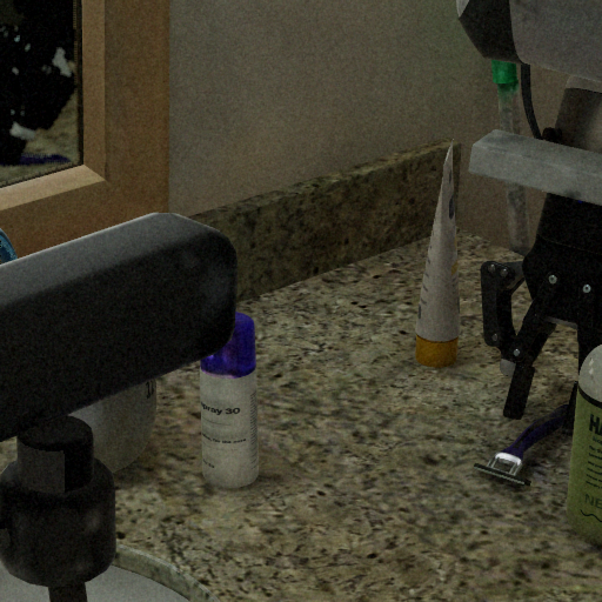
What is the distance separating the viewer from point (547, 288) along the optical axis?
1.546m

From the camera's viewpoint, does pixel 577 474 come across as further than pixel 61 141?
No

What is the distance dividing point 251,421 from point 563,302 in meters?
0.232

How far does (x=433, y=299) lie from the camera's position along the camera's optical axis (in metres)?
1.649

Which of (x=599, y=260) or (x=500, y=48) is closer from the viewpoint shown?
(x=500, y=48)

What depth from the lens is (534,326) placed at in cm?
154.8

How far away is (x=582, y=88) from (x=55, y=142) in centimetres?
37.2

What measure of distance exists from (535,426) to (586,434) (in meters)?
0.127

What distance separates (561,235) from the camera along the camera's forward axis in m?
1.524

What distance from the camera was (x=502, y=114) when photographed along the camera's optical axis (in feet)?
6.061

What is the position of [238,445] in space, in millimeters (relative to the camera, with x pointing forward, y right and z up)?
(1492, -41, -94)

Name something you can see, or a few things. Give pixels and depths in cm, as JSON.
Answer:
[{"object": "small white bottle", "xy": [233, 403], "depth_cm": 147.9}, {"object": "purple bathroom utensil", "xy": [516, 455], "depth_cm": 152.9}]

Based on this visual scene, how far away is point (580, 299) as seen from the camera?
1534mm

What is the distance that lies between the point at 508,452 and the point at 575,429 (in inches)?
3.79

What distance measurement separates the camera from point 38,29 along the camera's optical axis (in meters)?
1.564

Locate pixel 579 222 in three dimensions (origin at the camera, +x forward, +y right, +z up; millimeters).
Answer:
(1518, 185, 52)

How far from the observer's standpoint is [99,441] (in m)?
1.483

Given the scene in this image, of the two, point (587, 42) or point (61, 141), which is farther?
point (61, 141)
